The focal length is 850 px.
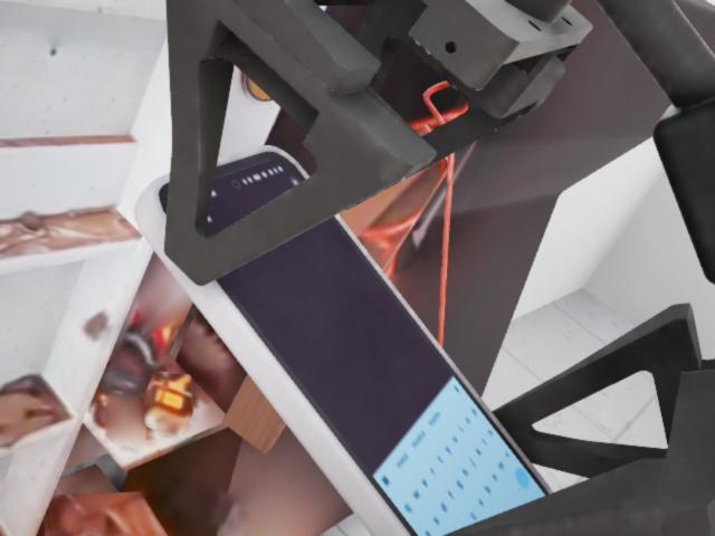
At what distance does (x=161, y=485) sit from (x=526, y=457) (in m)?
1.166

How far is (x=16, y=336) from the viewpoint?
3.388 ft

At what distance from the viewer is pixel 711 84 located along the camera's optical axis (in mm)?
199

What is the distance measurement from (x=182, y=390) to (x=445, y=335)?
0.670m

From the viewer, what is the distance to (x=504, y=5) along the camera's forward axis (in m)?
0.195

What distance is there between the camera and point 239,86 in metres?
0.993

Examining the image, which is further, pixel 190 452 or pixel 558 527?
pixel 190 452

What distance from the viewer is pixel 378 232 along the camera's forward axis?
1.001 m

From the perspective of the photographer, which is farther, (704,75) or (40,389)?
(40,389)

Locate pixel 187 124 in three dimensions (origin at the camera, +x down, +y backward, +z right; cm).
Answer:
(-3.4, -20.2, -4.0)

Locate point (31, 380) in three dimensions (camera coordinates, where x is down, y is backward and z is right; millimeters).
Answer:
(146, -1108, -424)

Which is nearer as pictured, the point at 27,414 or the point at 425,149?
the point at 425,149

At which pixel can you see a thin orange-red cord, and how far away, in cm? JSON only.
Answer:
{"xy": [444, 264], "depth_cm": 98.0}

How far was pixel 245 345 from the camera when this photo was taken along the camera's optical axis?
23.3 centimetres

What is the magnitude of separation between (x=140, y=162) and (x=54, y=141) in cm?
11.3

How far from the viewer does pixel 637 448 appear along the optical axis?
297 millimetres

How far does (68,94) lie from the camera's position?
33.69 inches

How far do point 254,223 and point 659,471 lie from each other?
10.8 centimetres
